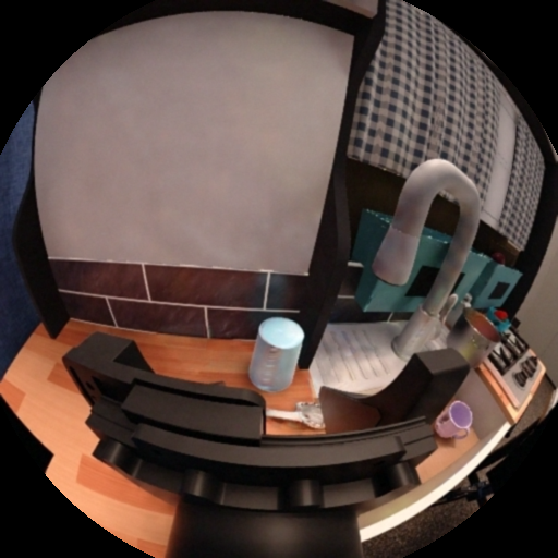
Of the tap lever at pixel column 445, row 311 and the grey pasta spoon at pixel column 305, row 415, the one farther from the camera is the tap lever.
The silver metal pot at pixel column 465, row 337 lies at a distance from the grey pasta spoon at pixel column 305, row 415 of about 27.2 centimeters.
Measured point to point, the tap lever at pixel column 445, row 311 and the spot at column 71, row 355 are 35.5 centimeters apart.
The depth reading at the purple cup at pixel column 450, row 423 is 18.2 centimeters.
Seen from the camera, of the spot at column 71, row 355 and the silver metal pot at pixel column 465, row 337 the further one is the silver metal pot at pixel column 465, row 337.
